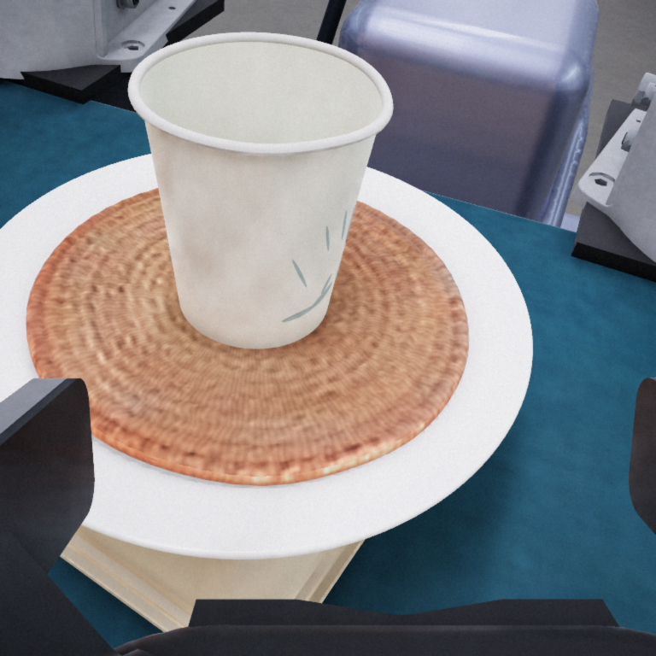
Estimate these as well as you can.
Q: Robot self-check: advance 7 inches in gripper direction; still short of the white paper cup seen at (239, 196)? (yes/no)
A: no
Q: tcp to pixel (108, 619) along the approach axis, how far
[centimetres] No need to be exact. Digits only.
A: 11
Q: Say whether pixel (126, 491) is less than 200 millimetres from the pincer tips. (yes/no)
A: yes
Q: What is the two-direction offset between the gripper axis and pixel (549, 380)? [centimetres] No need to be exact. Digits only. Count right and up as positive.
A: 10, -6
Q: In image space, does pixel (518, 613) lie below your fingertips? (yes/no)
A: yes
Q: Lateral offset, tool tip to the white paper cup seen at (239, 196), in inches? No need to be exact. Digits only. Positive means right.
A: -1
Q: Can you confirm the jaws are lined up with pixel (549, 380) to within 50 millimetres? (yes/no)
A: no
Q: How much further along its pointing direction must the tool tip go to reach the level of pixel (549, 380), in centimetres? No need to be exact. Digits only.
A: 22
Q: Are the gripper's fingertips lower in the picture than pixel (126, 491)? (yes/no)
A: no
